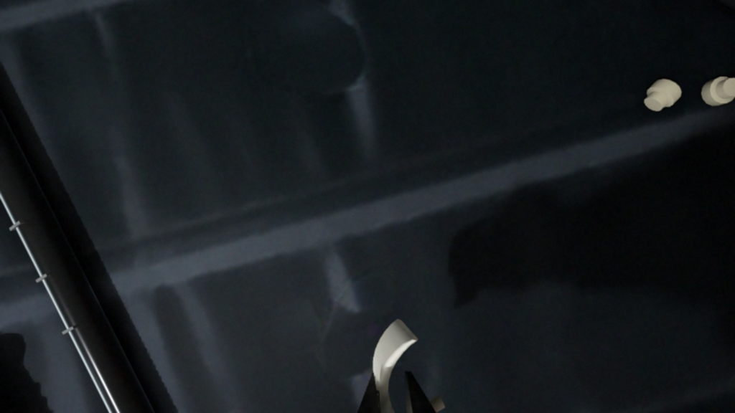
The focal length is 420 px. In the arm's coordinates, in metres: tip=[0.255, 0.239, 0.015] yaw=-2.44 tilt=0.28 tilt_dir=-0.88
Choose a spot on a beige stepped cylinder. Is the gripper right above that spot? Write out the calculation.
Beige stepped cylinder: at (715, 93)
Where the gripper would land: (382, 318)
Offset right in the image ≈ 0.147 m
Offset up in the image ≈ 0.101 m
Image right, in the arm's axes = (cos(yaw), sin(yaw)) = (cos(-2.44), sin(-2.44)) = (-0.764, -0.645)
Image up, in the arm's axes = (-sin(yaw), cos(yaw)) = (0.645, -0.764)
Move = offset right × image right + offset up × image up = 0.147 × (-0.764, -0.645) + 0.101 × (0.645, -0.764) = (-0.047, -0.172) m
New position = tip + move = (0.255, 0.239) + (-0.047, -0.172) = (0.208, 0.067) m
Length of the move = √((-0.047)² + (-0.172)²) = 0.178 m
Lined up (within 0.02 m)? 0.178 ≥ 0.02, so no
